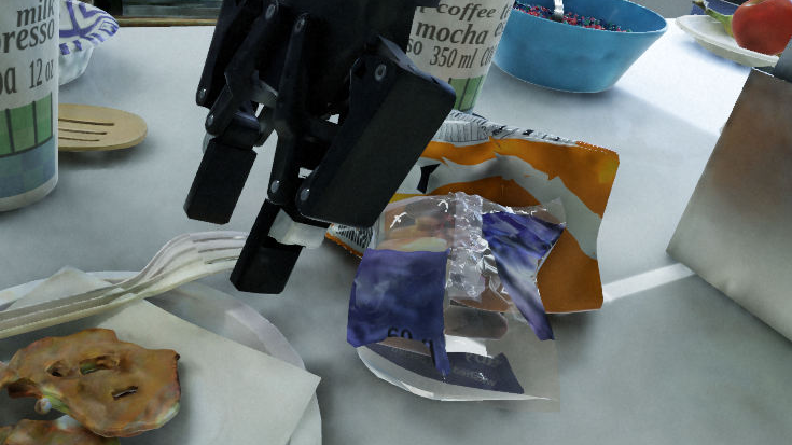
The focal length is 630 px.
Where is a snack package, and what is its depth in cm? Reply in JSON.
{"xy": [478, 343], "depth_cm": 22.7}
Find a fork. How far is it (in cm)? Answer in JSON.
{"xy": [174, 267], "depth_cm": 24.9}
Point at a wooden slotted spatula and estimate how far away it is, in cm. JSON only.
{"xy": [84, 134], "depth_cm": 37.7}
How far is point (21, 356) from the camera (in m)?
0.216
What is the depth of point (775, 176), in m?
0.301
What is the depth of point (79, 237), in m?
0.302
